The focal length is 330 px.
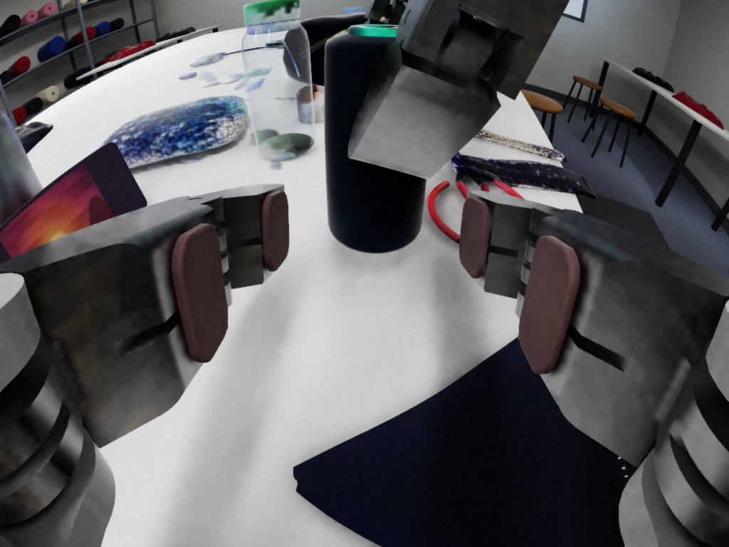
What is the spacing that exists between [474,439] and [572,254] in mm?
115

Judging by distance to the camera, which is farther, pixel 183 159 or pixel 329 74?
pixel 183 159

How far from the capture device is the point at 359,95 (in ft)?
0.39

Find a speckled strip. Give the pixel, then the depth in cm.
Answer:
(502, 139), 36.0 cm

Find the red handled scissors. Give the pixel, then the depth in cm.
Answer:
(432,214), 24.9 cm

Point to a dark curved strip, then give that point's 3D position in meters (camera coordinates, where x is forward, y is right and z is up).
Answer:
[505,172], at (0.299, 0.142, 0.102)

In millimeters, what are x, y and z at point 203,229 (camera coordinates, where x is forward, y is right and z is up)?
(66, -35, 10)

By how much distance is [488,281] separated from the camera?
0.373 ft

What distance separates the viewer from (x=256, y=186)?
135 millimetres

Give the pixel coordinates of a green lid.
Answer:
(285,9)

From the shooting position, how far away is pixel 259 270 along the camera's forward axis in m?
0.12

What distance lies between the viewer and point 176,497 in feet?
0.38

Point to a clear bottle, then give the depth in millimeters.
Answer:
[286, 61], 242 millimeters

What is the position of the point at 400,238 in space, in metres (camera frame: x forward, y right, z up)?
(0.173, 0.019, 0.019)

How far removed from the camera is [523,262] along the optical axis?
101 mm

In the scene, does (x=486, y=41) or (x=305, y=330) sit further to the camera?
(x=305, y=330)

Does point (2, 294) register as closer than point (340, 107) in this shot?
Yes

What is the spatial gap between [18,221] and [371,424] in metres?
0.31

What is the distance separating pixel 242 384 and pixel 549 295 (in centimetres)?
15.5

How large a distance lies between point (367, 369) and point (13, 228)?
1.004ft

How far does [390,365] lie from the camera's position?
0.562 feet

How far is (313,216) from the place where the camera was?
256mm
